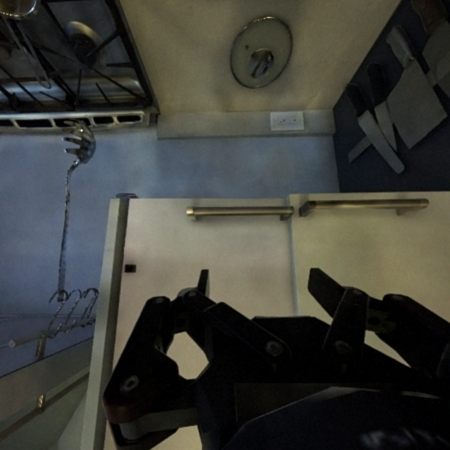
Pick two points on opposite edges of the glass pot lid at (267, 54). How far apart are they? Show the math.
True span ~ 16.9 cm
Opposite edges: (235, 39), (286, 64)
Span in the image = sqrt((286 - 235)**2 + (64 - 39)**2) = 57 px
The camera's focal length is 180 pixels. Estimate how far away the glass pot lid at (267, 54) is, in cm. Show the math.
Distance from the camera = focal length * true span / span in the image = 180 * 16.9 / 57 = 53.4 cm
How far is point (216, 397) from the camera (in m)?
0.058
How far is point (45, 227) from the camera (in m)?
0.670
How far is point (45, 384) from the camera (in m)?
0.262
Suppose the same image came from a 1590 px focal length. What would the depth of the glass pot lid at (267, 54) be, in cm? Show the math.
Distance from the camera = focal length * true span / span in the image = 1590 * 16.9 / 57 = 471.4 cm
